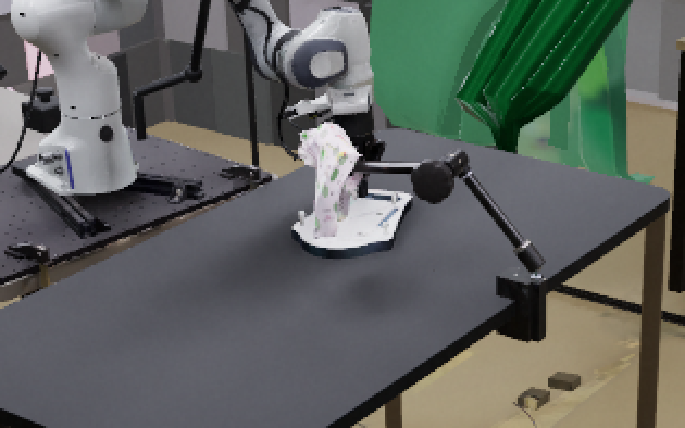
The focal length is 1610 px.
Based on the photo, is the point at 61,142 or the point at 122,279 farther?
the point at 61,142

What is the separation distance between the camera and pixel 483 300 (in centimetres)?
262.2

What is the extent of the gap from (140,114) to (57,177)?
0.36 m

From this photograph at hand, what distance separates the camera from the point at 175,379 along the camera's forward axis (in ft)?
7.92

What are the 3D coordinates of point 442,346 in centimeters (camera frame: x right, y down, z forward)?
(15.4, 20.4, 247.7)

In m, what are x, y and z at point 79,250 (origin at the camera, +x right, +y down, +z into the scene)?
(-0.465, 0.066, 2.874)

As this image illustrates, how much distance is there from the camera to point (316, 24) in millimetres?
2865

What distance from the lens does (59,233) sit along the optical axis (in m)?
2.94

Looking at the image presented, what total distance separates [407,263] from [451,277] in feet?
0.30

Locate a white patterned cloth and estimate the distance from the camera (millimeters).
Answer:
(335,168), 2601 millimeters

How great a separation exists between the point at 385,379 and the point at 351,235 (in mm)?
502

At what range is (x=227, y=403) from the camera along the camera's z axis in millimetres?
2339

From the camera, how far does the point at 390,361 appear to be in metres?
2.44

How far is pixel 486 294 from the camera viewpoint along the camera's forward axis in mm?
2644

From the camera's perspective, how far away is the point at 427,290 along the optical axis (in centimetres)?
266.9

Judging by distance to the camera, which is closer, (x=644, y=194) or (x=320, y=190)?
(x=320, y=190)

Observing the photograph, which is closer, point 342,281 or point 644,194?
point 342,281

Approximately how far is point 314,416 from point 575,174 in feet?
3.40
